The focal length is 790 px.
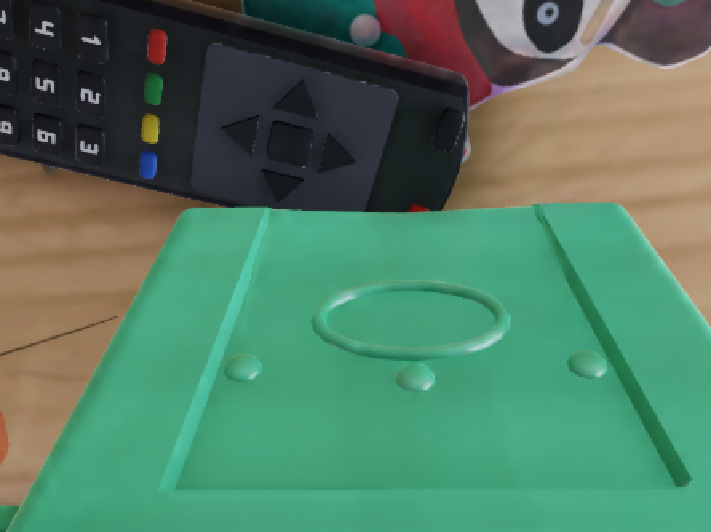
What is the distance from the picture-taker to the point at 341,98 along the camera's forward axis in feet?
0.493

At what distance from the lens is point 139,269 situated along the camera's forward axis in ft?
0.639

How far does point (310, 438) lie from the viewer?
0.078 m

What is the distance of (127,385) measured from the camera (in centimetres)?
8.3

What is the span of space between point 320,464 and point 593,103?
4.75 inches

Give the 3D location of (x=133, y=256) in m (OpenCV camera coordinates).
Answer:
(-0.053, -0.001, 0.193)

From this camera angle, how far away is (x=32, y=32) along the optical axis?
0.144 metres

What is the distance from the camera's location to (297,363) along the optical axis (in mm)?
88

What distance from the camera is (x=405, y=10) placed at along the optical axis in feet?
0.523

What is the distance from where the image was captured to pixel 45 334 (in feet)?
0.679

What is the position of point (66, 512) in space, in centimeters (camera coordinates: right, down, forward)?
(-2.6, 2.2, 6.8)
